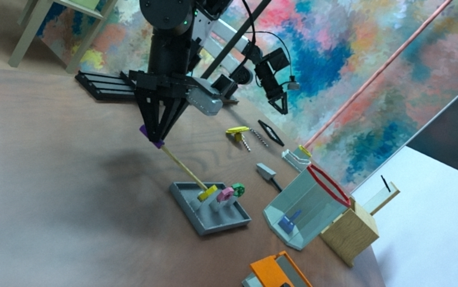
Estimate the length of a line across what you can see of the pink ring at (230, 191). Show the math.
Real size ≈ 3.1 cm
Edge pixels: (218, 202), (232, 188)
Size in pixels = √((232 - 218)² + (202 - 188)²) = 20 px
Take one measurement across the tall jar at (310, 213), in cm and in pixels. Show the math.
Real size ≈ 10.7 cm
Edge pixels: (285, 188), (325, 228)
Size in pixels = √((325 - 285)² + (228 - 188)²) = 57 px
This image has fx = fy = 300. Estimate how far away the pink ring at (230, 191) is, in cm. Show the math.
Depth = focal length × real size / size in pixels = 300 × 3.1 / 20 = 46.5 cm
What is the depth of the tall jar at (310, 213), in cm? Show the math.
Depth = focal length × real size / size in pixels = 300 × 10.7 / 57 = 56.3 cm
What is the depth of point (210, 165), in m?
0.641
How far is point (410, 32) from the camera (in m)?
1.605
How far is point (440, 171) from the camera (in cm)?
110.2
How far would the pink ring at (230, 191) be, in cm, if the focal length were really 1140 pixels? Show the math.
Depth = focal length × real size / size in pixels = 1140 × 3.1 / 20 = 176.7 cm
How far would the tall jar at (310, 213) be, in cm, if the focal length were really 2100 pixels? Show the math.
Depth = focal length × real size / size in pixels = 2100 × 10.7 / 57 = 394.2 cm
